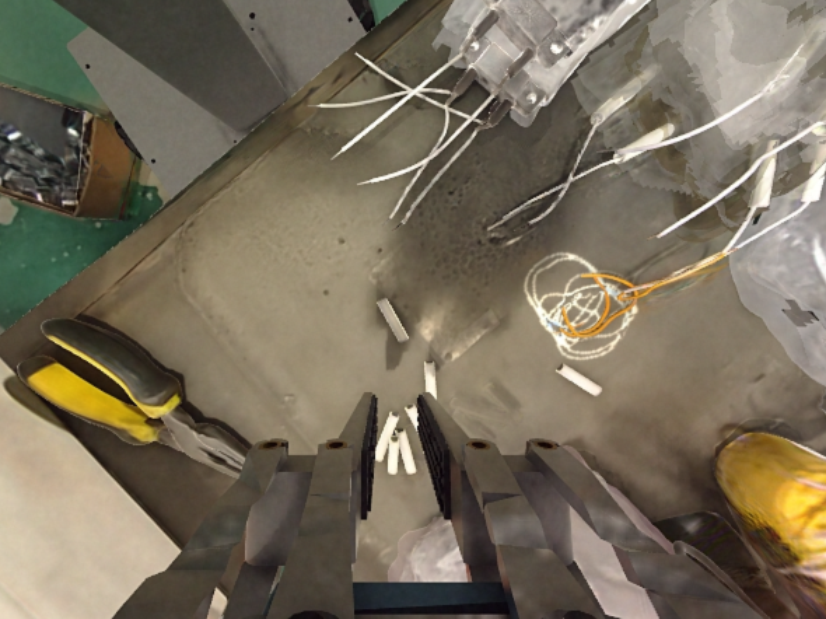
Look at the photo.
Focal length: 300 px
1. In the approach direction, what's the distance between the fingertips and pixel [80, 595]?
[A] 8.0 centimeters
[B] 3.8 centimeters
[B] 3.8 centimeters
2. Horizontal alignment with pixel [125, 489] requires moving which way, left or right?
[A] right
[B] left
[B] left
3. Is pixel [80, 595] higher or lower than the gripper's aim point in the wrist camera, and by what distance?
[A] 11.8 centimeters up
[B] 11.8 centimeters down
[B] 11.8 centimeters down
4. What would it take, sideways and vertically, for the arm to point at pixel [7, 371]?
[A] 28.8 centimeters left / 1.2 centimeters up
[B] 28.8 centimeters right / 1.2 centimeters up
[A] 28.8 centimeters left / 1.2 centimeters up
5. Up or down in my own frame, to aim at pixel [125, 489]?
[A] down
[B] up
[A] down
6. In gripper-forward terms, how far away is pixel [7, 371] from the tips?
[A] 2.9 centimeters
[B] 6.1 centimeters
[B] 6.1 centimeters
7. From the tips of the fingers, how far forward along the approach axis is pixel [125, 489]?
[A] 8.8 centimeters
[B] 4.4 centimeters
[A] 8.8 centimeters
